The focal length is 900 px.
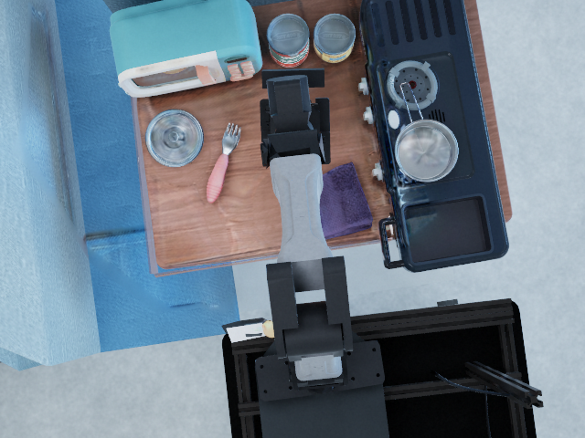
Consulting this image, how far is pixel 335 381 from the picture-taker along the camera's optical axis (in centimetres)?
130.6

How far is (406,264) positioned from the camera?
1427 millimetres

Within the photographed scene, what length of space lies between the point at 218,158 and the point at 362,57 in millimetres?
290

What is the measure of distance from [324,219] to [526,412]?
46.3 centimetres

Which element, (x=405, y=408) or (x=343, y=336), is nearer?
(x=343, y=336)

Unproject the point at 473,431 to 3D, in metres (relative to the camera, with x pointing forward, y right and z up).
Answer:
(1.490, 0.299, -0.350)

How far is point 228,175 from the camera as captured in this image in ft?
4.87

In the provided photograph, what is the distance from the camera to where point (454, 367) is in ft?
4.92

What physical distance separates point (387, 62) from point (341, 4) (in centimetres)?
13.8

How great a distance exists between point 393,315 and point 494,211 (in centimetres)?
23.3

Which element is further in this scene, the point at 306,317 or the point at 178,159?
the point at 178,159

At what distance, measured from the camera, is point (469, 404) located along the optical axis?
1.49 meters

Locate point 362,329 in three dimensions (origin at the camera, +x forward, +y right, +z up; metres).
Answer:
(1.468, 0.114, -0.180)

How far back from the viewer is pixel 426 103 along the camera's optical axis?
1437 millimetres

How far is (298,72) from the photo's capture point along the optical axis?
4.252 ft

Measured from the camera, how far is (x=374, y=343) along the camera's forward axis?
1431mm
